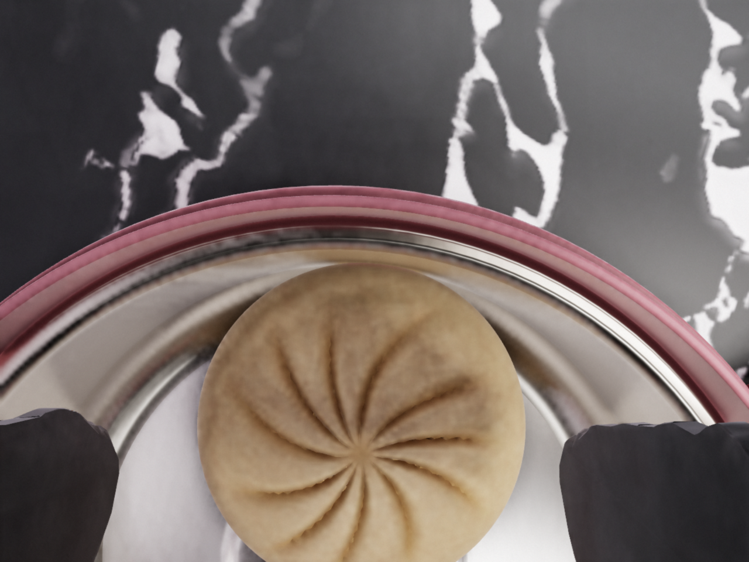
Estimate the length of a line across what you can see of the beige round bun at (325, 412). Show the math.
True size ≈ 5.7 cm
Endpoints: (197, 412), (524, 412)
Size in pixels = 524 − 197 = 327 px
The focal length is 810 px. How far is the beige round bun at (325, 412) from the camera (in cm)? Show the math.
Depth = focal length × true size ÷ size in pixels = 810 × 5.7 ÷ 327 = 14.1 cm
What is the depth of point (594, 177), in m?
0.170
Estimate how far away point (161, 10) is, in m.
0.169
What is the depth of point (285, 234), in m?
0.116
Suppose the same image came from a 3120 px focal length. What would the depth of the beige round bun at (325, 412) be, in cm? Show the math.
Depth = focal length × true size ÷ size in pixels = 3120 × 5.7 ÷ 327 = 54.4 cm
